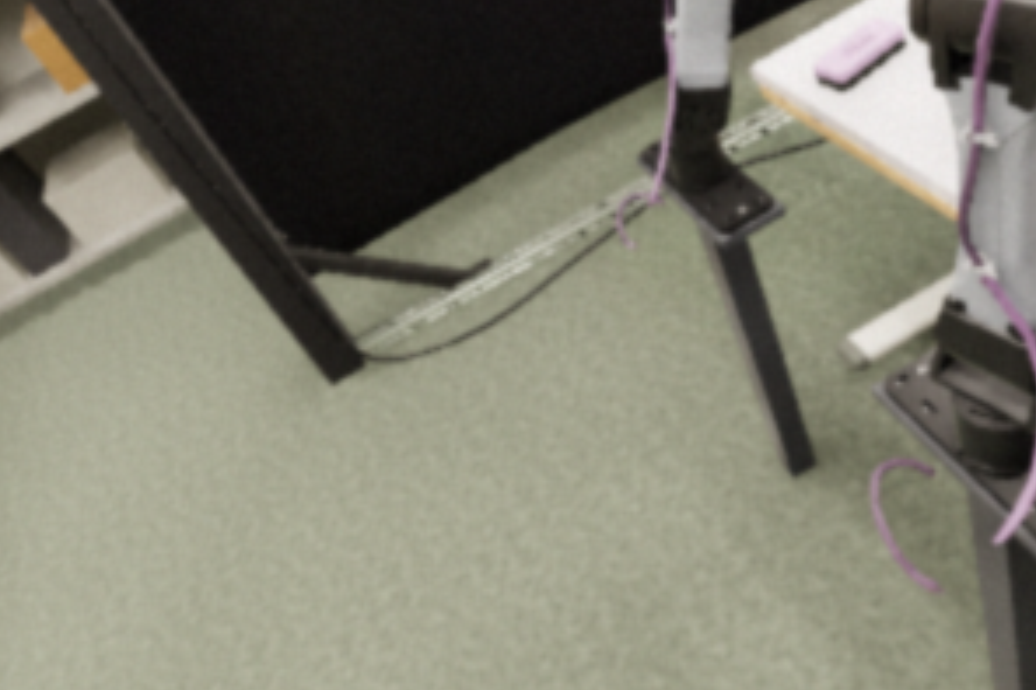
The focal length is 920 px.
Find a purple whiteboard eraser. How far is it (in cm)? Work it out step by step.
Pixel: (838, 71)
Opposite edges: (821, 83), (900, 24)
Size in the image = sqrt((900 - 821)^2 + (83 - 24)^2) = 99 px
True size: about 11.8 cm
Distance = focal length * true size / size in the image = 920 * 11.8 / 99 = 109.7 cm
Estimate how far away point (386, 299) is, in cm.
215.8
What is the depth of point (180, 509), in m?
1.916
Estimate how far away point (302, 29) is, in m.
1.779
